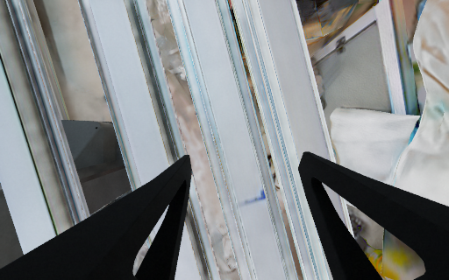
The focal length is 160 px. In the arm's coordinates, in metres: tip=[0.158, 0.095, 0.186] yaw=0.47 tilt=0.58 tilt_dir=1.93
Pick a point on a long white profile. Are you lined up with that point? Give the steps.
Long white profile: at (199, 57)
Going straight down, the gripper lands at: (227, 148)
Offset right in the picture ≈ -0.036 m
Offset up in the picture ≈ 0.118 m
Picture right, in the arm's axes = (cos(yaw), sin(yaw)) = (cos(0.47), sin(0.47)) = (0.892, 0.453)
Picture up, in the arm's axes = (-sin(yaw), cos(yaw)) = (-0.453, 0.892)
Move = offset right × picture right + offset up × picture up = -0.036 × (0.892, 0.453) + 0.118 × (-0.453, 0.892) = (-0.086, 0.089) m
Goal = tip + move = (0.158, 0.095) + (-0.086, 0.089) = (0.072, 0.184) m
Distance to move = √((-0.086)² + 0.089²) = 0.124 m
Lined up (within 0.02 m)? 0.124 ≥ 0.02, so no
